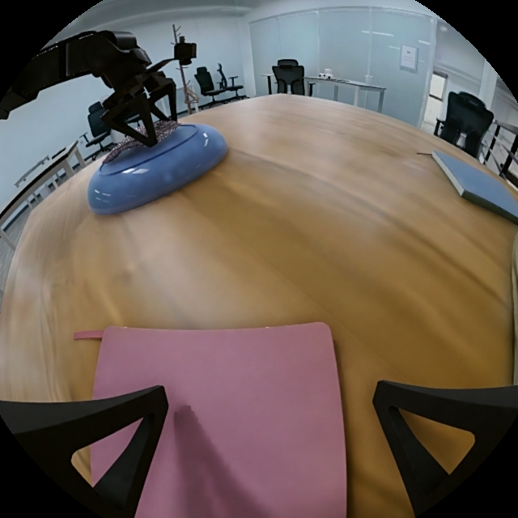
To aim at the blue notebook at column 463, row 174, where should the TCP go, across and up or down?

right: 13 in, then up: 8 in

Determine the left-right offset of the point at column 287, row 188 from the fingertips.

right: 1 in

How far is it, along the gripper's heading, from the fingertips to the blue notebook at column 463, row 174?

about 5 in

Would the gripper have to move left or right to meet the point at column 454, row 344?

right

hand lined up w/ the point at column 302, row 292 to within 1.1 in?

no

